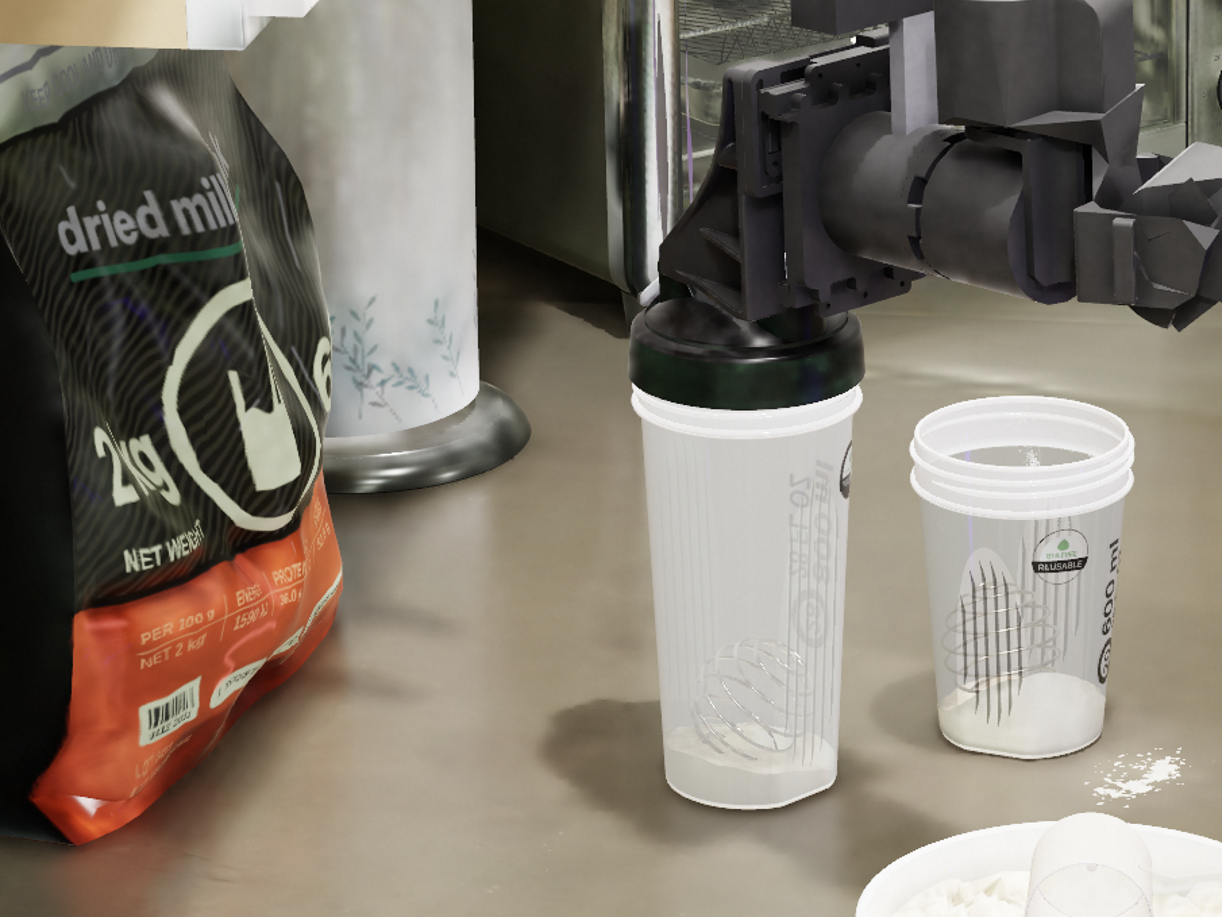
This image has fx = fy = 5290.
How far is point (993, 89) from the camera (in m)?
1.952
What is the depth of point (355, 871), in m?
2.121
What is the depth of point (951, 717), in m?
2.218
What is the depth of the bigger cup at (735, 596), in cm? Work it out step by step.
Actual span ≈ 7.7 cm
Edge pixels: (653, 596), (843, 597)
Span in the image = √((843 - 653)² + (597 - 596)²) = 190 px
Depth = focal length · actual span / span in the image = 5290 · 7.7 / 190 = 214.4 cm
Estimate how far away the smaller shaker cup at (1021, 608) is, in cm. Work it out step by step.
Actual span ≈ 15.5 cm
Edge pixels: (1021, 395), (1021, 758)
Span in the image = 758 - 395 = 363 px
Depth = focal length · actual span / span in the image = 5290 · 15.5 / 363 = 225.9 cm
